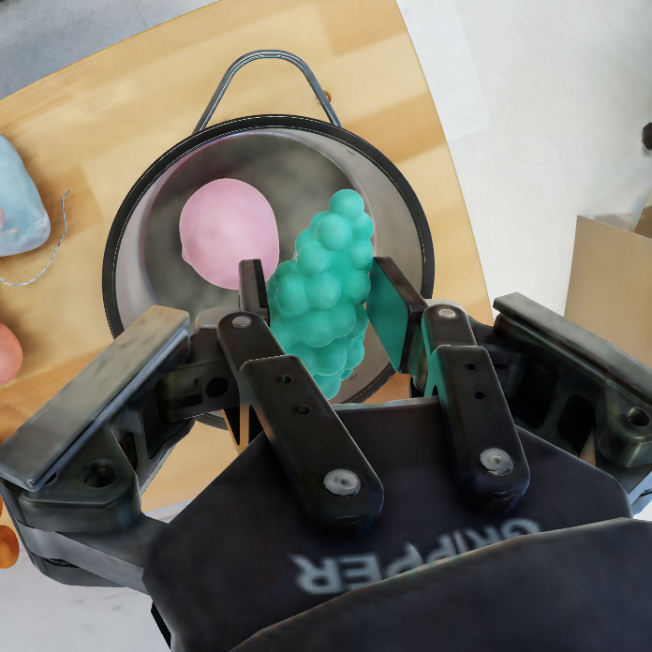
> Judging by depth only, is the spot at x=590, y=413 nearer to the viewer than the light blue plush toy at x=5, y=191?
Yes.
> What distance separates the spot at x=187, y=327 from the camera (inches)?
Approximately 10.1 in.
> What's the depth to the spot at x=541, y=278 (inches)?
Maybe 38.9 in.
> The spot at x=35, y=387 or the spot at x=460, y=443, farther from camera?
The spot at x=35, y=387 lies farther out.
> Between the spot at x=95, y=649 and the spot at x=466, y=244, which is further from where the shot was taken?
The spot at x=466, y=244, by depth.
